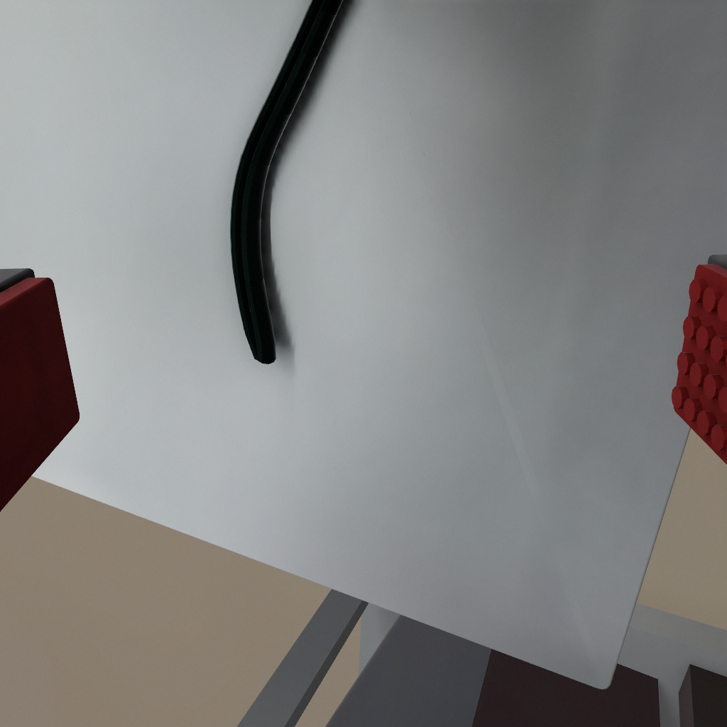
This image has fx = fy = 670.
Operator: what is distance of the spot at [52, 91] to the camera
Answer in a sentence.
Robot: I'd say 26.6 centimeters.
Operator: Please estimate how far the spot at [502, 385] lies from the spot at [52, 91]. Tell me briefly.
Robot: Estimated: 20.9 centimeters.
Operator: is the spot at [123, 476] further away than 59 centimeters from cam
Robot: no
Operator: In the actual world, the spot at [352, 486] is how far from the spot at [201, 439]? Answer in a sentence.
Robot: They're about 7.5 centimeters apart.
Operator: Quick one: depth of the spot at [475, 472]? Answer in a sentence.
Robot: I'd say 25.1 centimeters.
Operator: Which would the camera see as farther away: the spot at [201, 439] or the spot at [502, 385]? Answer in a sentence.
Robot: I'd go with the spot at [201, 439].
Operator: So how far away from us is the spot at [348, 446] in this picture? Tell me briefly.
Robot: 27.1 centimeters, roughly.
